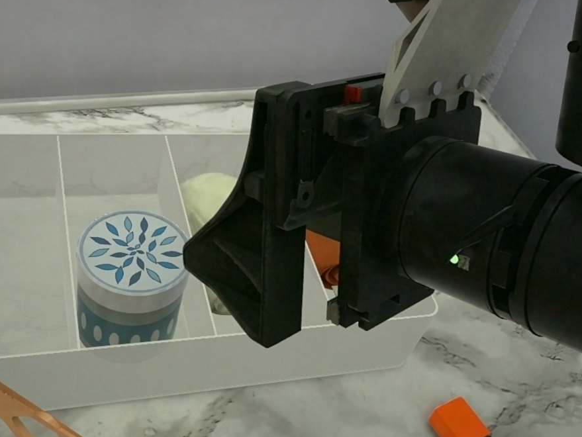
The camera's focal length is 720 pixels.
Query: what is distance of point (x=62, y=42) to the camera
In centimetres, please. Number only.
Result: 56
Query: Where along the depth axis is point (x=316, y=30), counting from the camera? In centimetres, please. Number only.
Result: 65
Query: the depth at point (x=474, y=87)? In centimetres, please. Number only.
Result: 29
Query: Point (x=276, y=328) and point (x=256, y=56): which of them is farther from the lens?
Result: point (x=256, y=56)
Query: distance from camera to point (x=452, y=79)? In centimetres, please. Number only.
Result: 28
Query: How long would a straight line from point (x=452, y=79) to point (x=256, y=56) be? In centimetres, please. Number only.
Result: 39
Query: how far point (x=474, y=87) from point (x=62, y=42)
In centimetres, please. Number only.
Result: 38
